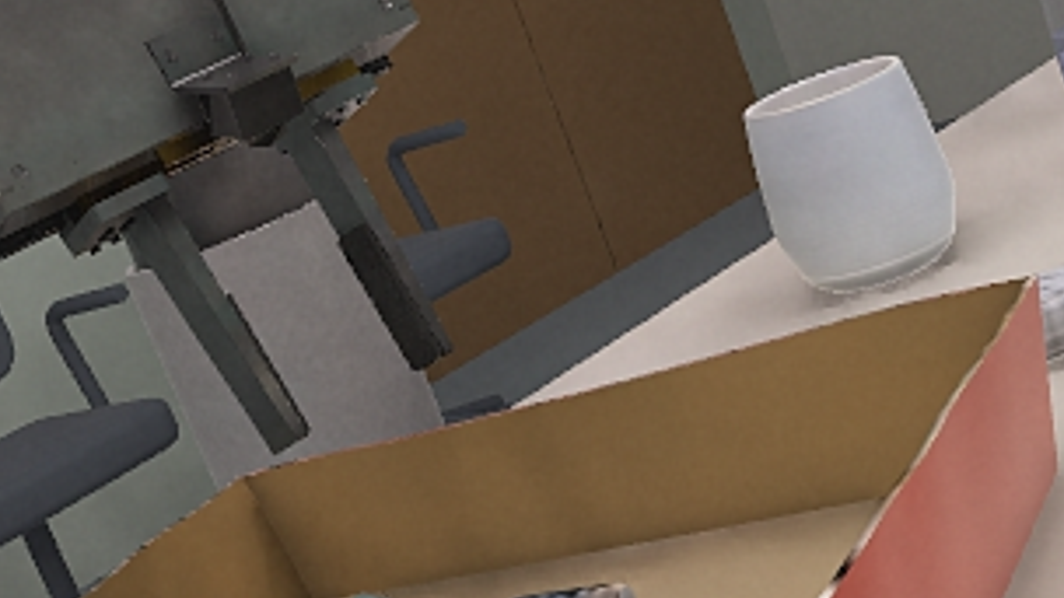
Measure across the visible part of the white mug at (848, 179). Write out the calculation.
Physical size ≈ 9.0 cm
Endpoints: (766, 207), (940, 149)
Size in pixels = √((940 - 766)² + (207 - 149)²) = 183 px
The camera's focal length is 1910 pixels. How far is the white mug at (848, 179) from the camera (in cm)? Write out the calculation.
Depth = focal length × physical size / size in pixels = 1910 × 9.0 / 183 = 93.9 cm
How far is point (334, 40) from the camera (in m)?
0.64
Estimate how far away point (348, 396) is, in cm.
120.6
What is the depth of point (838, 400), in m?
0.67
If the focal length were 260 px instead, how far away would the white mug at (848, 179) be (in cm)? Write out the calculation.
Depth = focal length × physical size / size in pixels = 260 × 9.0 / 183 = 12.8 cm
